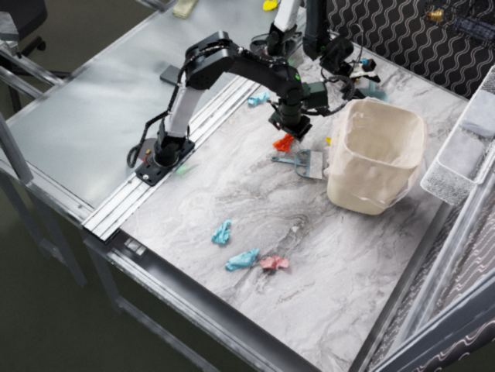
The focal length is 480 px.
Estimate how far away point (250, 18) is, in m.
1.851
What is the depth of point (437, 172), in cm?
103.7
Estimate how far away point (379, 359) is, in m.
1.115
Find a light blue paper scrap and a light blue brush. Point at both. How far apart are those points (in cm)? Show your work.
Light blue paper scrap: at (266, 94), depth ~ 162.6 cm
Light blue brush: at (311, 167), depth ~ 147.3 cm
Offset across the image ~ 28.6 cm
Depth offset = 162.6 - 147.3 = 15.3 cm
Distance = sqrt(offset across the image**2 + depth offset**2) = sqrt(28.6**2 + 15.3**2) = 32.4 cm
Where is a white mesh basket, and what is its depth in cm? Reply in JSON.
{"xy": [482, 162], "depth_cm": 113.1}
